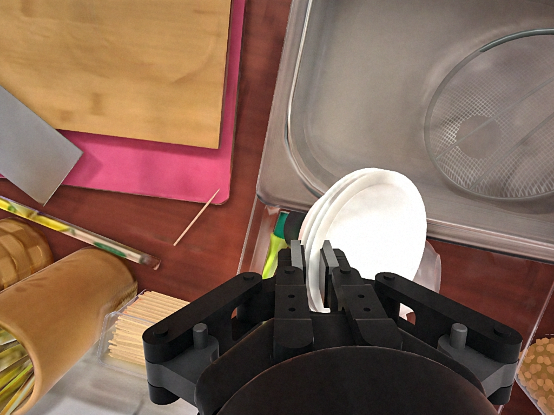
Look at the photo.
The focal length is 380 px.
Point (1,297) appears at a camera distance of 307 millimetres.
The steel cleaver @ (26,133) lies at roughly 397 millimetres from the camera.
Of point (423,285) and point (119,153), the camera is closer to point (423,285).
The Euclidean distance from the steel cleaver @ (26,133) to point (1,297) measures 179 millimetres.
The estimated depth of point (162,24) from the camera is 369 millimetres.
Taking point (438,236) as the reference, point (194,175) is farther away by 147 millimetres.
